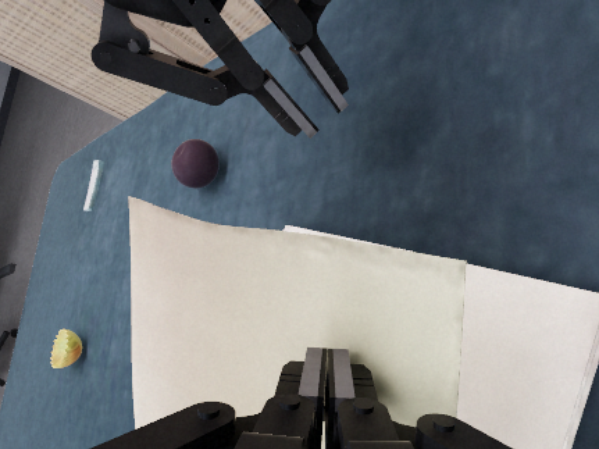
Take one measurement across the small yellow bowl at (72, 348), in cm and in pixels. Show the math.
True size ~ 4.2 cm
Edges: (63, 366), (71, 331)
Apparent size = sqrt((71 - 63)**2 + (366 - 331)**2) = 36 px
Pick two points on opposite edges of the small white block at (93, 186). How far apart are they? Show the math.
True size ~ 7.7 cm
Edges: (88, 211), (99, 159)
Apparent size = sqrt((99 - 88)**2 + (211 - 159)**2) = 53 px
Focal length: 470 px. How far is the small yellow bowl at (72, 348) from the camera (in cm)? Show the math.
Distance from the camera = focal length * true size / apparent size = 470 * 4.2 / 36 = 54.8 cm
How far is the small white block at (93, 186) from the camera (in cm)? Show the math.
Distance from the camera = focal length * true size / apparent size = 470 * 7.7 / 53 = 68.3 cm
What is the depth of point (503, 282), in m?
0.238
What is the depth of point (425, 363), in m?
0.133
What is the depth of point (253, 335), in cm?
19.7
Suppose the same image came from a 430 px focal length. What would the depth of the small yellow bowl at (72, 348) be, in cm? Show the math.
Distance from the camera = focal length * true size / apparent size = 430 * 4.2 / 36 = 50.2 cm
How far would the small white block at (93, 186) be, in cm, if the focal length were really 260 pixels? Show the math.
Distance from the camera = focal length * true size / apparent size = 260 * 7.7 / 53 = 37.8 cm
